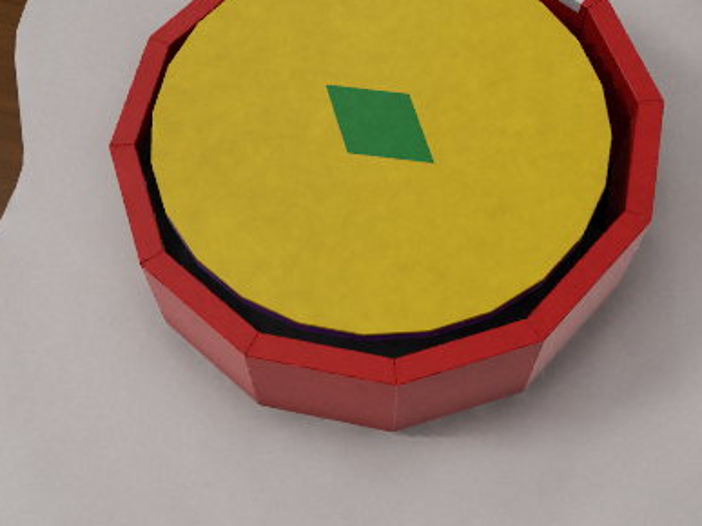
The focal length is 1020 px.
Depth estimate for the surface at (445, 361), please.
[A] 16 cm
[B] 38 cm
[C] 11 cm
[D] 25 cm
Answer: [D]
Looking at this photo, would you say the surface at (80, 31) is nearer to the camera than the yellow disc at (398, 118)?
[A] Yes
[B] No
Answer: [B]
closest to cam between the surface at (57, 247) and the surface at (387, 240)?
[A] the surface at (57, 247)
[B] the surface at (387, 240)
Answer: [B]
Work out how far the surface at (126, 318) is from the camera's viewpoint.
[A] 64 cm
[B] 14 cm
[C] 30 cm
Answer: [C]
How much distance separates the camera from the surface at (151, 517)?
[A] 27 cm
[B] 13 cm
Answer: [A]
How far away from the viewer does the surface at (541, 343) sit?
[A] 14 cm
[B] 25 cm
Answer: [B]
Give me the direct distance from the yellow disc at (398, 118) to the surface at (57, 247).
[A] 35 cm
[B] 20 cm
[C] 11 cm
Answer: [C]
